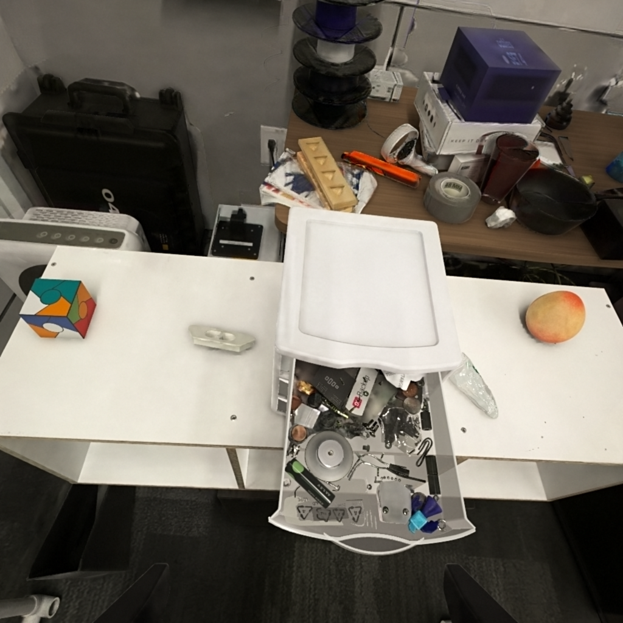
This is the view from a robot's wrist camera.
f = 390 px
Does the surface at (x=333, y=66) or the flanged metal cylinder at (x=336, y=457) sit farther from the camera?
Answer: the surface at (x=333, y=66)
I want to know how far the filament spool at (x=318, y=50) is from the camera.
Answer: 91.6cm
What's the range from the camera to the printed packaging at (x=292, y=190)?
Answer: 84.9cm
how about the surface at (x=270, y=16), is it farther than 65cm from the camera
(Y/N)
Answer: Y
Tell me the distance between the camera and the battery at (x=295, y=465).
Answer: 34.8cm
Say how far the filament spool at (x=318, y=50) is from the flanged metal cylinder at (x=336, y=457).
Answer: 93.3cm
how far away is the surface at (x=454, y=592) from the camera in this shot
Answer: 11.4cm
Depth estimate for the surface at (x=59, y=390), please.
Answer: 49.1cm
